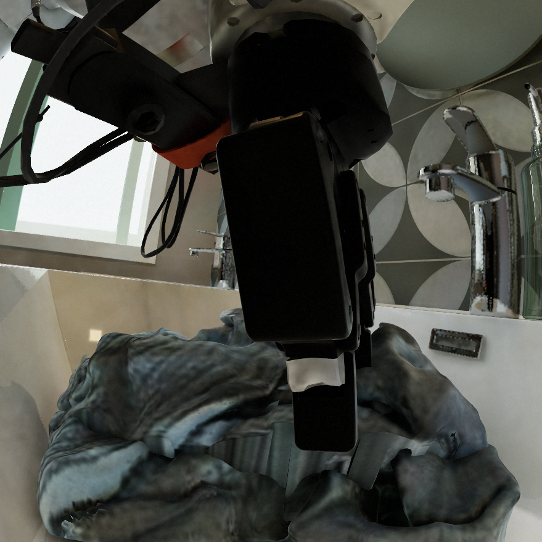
What's the depth to the chrome tap at (488, 262)?
Answer: The chrome tap at (488, 262) sits 244 millimetres from the camera.
I'm trying to figure out if the surface at (441, 290) or the grey cloth at (203, 481) is closer to the camera. Which?
Answer: Comparing the surface at (441, 290) and the grey cloth at (203, 481), the smaller distance from the camera belongs to the grey cloth at (203, 481).
Work out how far the surface at (245, 452) is from the camera's viewpoint.
Answer: Relative to the camera, the surface at (245, 452) sits at a depth of 128 millimetres.
Distance from camera: which is greater, the surface at (421, 267) or the surface at (261, 58)?
Answer: Measured from the camera, the farther of the surface at (421, 267) and the surface at (261, 58) is the surface at (421, 267).
